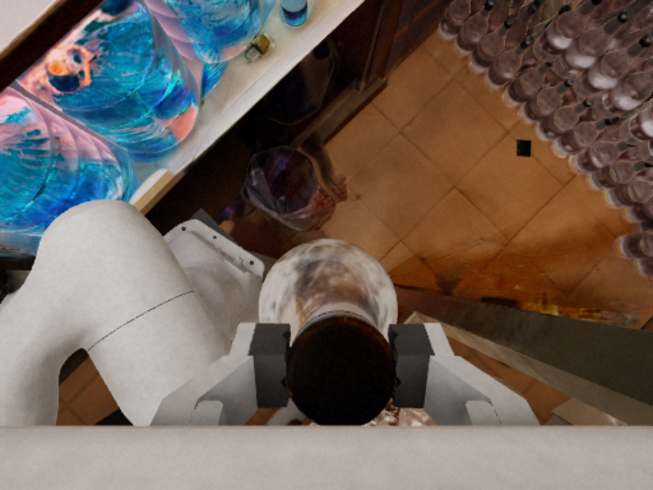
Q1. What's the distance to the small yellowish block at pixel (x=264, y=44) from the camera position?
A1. Roughly 102.6 centimeters.

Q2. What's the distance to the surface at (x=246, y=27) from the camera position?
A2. Roughly 96.6 centimeters.

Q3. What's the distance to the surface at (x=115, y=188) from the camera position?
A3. Roughly 96.4 centimeters.

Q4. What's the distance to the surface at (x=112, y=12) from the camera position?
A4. Roughly 66.2 centimeters.

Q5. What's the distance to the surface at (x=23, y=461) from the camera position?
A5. Roughly 7.2 centimeters.

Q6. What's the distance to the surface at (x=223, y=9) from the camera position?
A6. Roughly 86.4 centimeters.

